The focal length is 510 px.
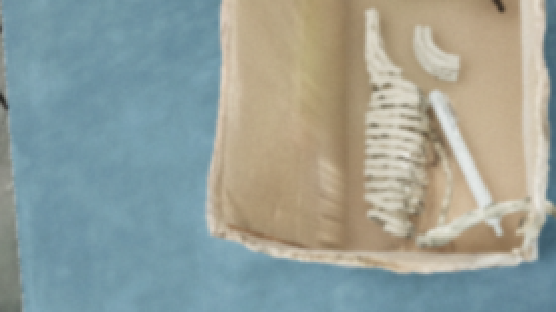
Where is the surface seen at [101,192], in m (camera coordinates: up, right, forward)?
(-0.033, -0.145, 0.463)

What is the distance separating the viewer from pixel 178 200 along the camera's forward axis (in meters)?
0.427

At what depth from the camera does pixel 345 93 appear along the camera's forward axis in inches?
14.74

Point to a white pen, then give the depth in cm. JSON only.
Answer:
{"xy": [462, 156], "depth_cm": 31.9}

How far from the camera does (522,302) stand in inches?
11.53

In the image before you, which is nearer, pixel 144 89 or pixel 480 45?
pixel 480 45

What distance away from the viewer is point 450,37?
1.159 feet

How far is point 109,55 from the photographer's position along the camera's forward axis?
498 mm

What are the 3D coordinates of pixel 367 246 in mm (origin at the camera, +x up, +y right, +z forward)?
(-63, 63, 342)

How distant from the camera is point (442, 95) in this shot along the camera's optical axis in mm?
339

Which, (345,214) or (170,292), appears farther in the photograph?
(170,292)

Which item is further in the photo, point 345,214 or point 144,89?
point 144,89

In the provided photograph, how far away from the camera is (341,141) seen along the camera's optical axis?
1.169 feet

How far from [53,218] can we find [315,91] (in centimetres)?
28.3

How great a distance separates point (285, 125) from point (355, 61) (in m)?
0.128

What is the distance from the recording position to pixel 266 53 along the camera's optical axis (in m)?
0.271

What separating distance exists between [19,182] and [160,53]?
176mm

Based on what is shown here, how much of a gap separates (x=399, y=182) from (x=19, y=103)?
38.9 cm
